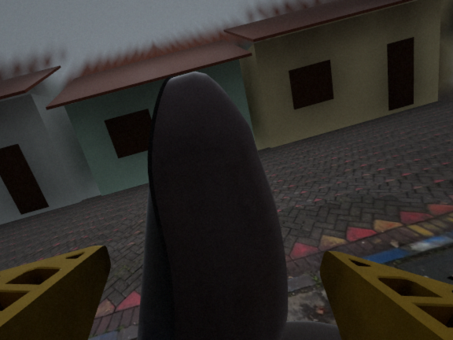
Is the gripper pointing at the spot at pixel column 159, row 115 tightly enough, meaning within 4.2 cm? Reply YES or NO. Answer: NO
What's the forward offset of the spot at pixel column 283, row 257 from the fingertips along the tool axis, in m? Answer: Close to 0.012 m.
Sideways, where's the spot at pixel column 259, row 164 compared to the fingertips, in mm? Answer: Should be 21 mm right.
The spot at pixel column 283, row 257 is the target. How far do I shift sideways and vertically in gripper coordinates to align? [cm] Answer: It's 3.7 cm right and 1.3 cm down in the gripper's frame.
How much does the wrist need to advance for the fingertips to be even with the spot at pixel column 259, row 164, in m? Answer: The spot at pixel column 259, row 164 is 0.021 m ahead.
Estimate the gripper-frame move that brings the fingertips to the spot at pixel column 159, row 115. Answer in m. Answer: The fingertips will meet the spot at pixel column 159, row 115 after a gripper-frame move of 0.022 m left, 0.060 m up and 0.009 m forward.
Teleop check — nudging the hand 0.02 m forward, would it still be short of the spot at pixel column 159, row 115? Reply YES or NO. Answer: NO
